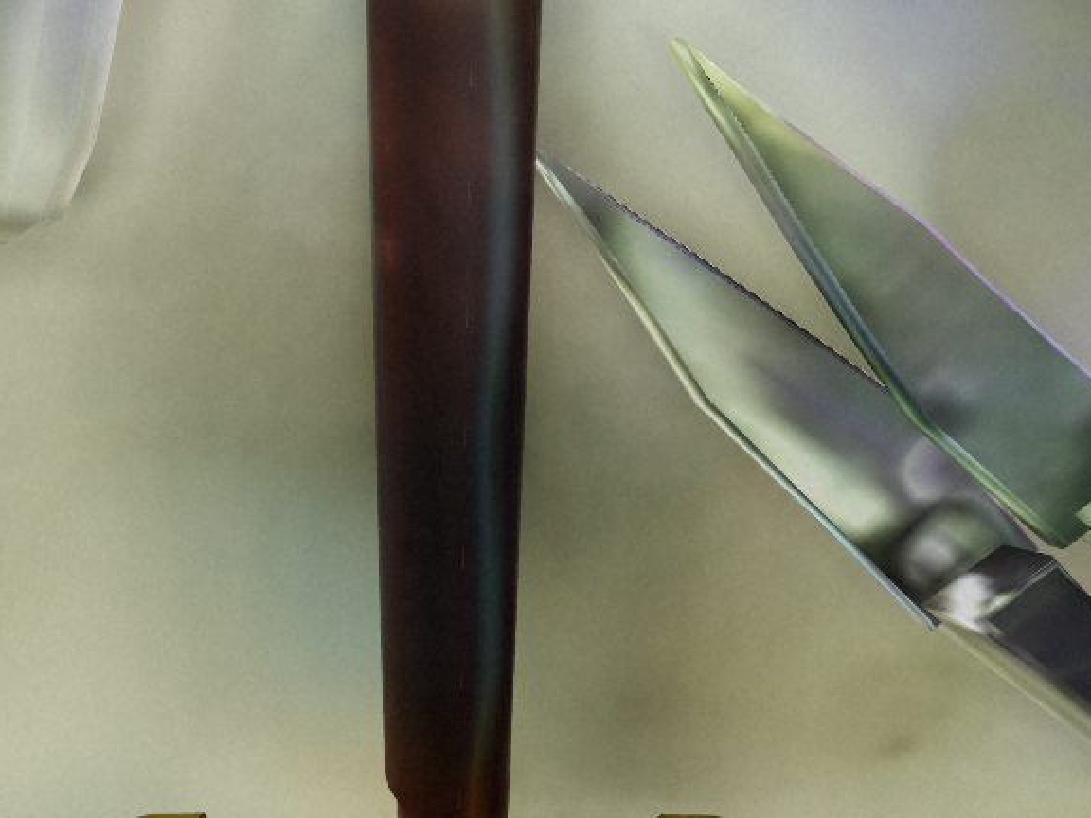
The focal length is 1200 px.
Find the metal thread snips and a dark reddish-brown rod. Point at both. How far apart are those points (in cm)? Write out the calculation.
Metal thread snips: pixel (1035, 423), depth ≈ 8.7 cm
Dark reddish-brown rod: pixel (440, 216), depth ≈ 7.9 cm
Gap in the image plane ≈ 4.6 cm
Depth gap = 8.7 - 7.9 = 0.8 cm
Total distance = √(gap in the image plane² + depth gap²) = √(4.6² + 0.8²) = 4.7 cm
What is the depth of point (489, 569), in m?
0.092
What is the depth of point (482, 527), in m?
0.090
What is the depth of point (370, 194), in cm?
8.6
